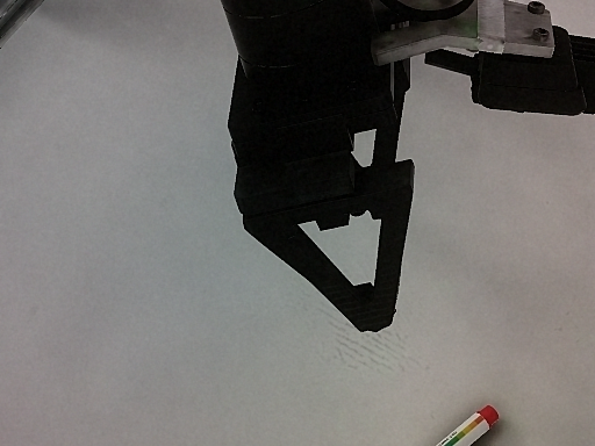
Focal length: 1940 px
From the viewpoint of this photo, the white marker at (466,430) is 92 cm away.
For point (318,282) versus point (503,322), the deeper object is point (503,322).
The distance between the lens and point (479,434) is 92 cm.
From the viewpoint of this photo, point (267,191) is 73 cm away.
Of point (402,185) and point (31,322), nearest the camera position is point (402,185).
